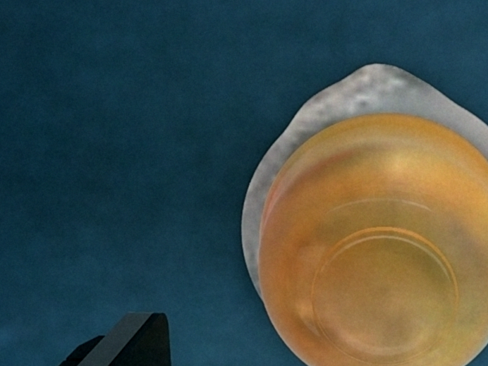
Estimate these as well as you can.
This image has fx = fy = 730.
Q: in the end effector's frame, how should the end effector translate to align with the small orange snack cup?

0.0 inches to the right, 0.8 inches up.

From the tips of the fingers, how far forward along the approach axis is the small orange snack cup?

Roughly 1.2 inches.

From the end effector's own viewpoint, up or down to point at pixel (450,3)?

Up.

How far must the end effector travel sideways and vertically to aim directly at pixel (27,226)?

4.5 inches to the left, 0.1 inches up.

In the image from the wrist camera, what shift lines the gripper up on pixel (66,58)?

3.8 inches to the left, 2.2 inches up.

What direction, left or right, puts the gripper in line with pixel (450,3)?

Right.

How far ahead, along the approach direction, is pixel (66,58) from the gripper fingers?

Roughly 3.2 inches.

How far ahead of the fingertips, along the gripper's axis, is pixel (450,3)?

Roughly 3.2 inches.

